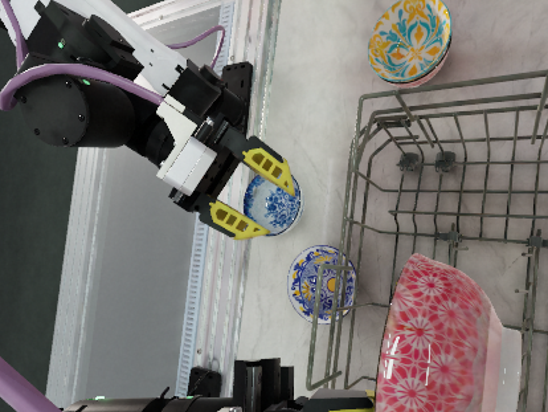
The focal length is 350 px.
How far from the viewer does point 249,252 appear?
701mm

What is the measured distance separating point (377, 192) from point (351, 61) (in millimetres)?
243

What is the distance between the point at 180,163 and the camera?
0.948 ft

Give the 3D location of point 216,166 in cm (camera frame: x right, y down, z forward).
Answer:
(-4.9, -3.4, 36.2)

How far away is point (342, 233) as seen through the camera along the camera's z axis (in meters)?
0.401

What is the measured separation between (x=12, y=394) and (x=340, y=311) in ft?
1.097

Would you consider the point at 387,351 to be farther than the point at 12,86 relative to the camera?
No

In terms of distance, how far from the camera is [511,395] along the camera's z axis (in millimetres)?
138

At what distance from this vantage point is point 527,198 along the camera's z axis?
0.422 meters

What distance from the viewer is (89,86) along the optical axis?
0.316 meters

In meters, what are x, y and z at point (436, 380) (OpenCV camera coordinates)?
(0.072, 0.077, 0.133)

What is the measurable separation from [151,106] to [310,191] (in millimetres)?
316

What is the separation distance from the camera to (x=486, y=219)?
1.463 ft

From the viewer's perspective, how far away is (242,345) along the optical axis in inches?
25.31

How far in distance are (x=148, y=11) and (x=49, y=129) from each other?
2.700 ft
